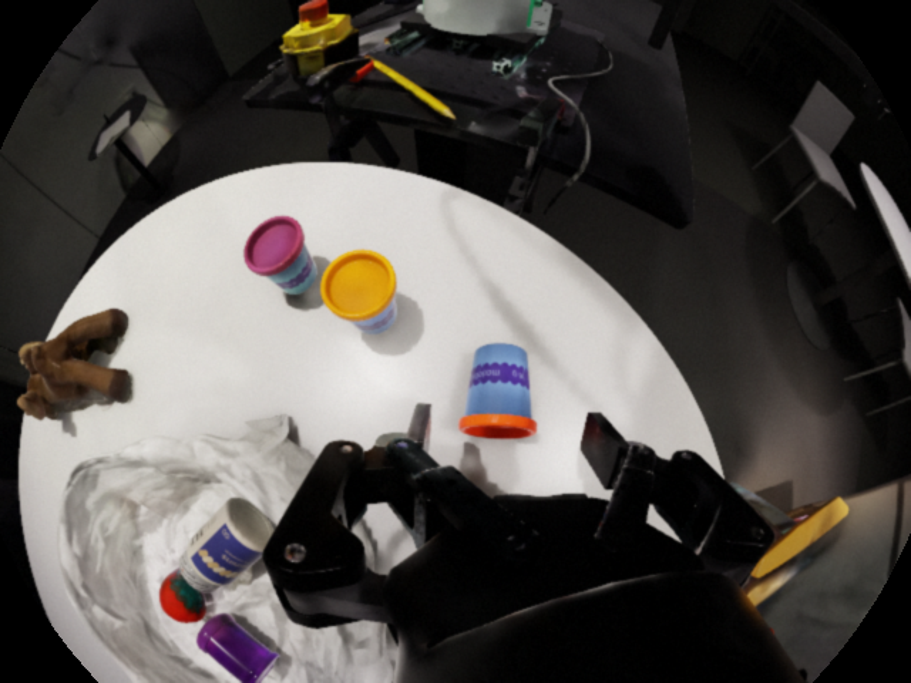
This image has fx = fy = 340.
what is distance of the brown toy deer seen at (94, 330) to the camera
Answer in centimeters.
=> About 21.2 centimetres
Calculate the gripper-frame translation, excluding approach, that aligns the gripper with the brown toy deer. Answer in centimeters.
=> 40.4 centimetres left, then 3.8 centimetres up
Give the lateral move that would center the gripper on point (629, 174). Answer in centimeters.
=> 15.1 centimetres right
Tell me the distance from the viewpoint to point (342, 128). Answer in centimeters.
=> About 34.0 centimetres
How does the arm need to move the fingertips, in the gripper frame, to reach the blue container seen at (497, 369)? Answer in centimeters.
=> 0.0 centimetres left, then 1.1 centimetres up, then 4.7 centimetres forward
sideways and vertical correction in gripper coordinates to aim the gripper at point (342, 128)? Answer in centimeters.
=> 16.4 centimetres left, then 24.6 centimetres up
